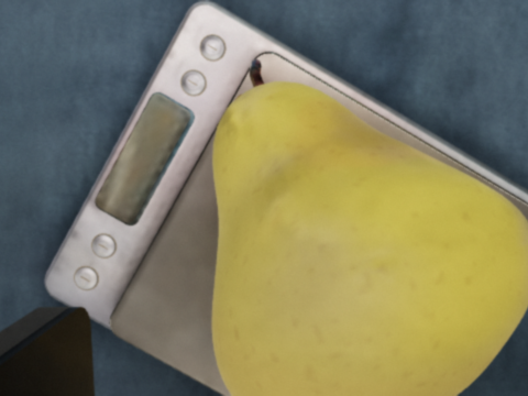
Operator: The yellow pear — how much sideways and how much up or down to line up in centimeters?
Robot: 0.6 cm left and 2.0 cm up.
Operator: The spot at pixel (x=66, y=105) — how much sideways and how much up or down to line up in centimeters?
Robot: 8.9 cm left and 4.5 cm up.
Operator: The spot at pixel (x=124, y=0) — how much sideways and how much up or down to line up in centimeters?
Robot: 6.9 cm left and 7.7 cm up.
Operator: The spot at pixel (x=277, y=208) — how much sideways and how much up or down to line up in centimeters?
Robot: 1.4 cm left and 2.2 cm up.
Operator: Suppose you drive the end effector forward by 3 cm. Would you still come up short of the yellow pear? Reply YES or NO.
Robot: NO
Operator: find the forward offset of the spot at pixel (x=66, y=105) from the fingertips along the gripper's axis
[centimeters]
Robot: 9.9 cm or so.
